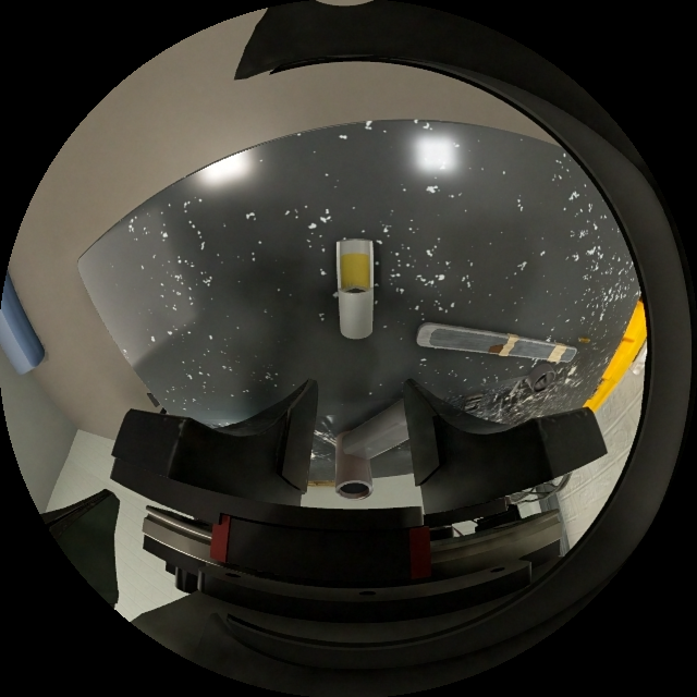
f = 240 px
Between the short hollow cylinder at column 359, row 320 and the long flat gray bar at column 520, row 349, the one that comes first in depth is the short hollow cylinder.
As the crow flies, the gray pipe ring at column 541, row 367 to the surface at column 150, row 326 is 381 mm.
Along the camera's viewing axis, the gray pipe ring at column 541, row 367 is 193 mm out.
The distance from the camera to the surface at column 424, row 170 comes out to 105 mm.
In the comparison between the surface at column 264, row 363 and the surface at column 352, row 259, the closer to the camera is the surface at column 352, row 259.
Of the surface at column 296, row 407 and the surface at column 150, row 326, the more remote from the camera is the surface at column 150, row 326.
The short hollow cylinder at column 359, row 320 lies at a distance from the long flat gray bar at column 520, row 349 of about 150 mm.
